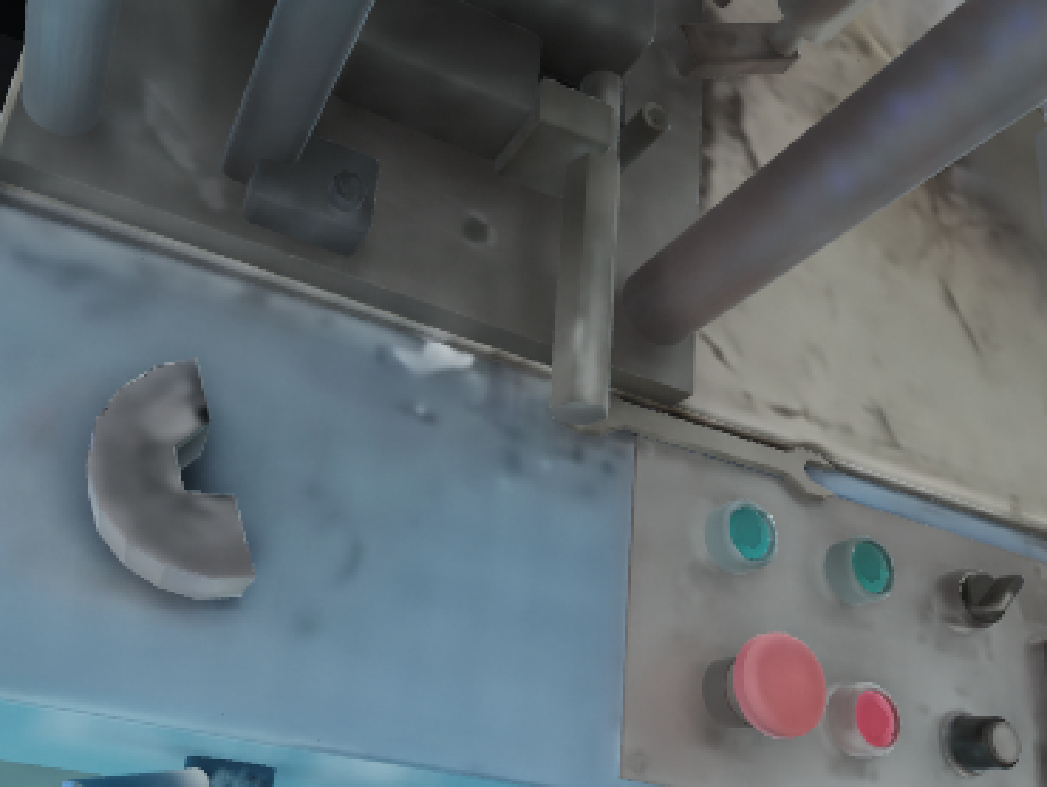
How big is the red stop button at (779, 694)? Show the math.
Actual size ≈ 3.8 cm
Edge pixels: (779, 634), (779, 738)
Size in pixels = 738 − 634 = 104 px
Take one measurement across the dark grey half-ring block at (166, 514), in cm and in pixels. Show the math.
Actual size ≈ 7.0 cm
Edge pixels: (130, 382), (189, 596)
Size in pixels = √((189 − 130)² + (596 − 382)²) = 222 px
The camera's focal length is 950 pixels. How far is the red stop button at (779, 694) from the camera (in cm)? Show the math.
Depth = focal length × actual size ÷ size in pixels = 950 × 3.8 ÷ 104 = 34.7 cm
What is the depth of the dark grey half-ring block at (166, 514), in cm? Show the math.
Depth = focal length × actual size ÷ size in pixels = 950 × 7.0 ÷ 222 = 30.0 cm
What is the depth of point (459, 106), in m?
0.37
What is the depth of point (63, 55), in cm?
28.8
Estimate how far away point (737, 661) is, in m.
0.36
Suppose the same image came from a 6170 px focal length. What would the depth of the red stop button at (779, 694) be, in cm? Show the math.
Depth = focal length × actual size ÷ size in pixels = 6170 × 3.8 ÷ 104 = 225.4 cm
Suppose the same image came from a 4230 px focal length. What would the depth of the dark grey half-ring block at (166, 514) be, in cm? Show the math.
Depth = focal length × actual size ÷ size in pixels = 4230 × 7.0 ÷ 222 = 133.4 cm
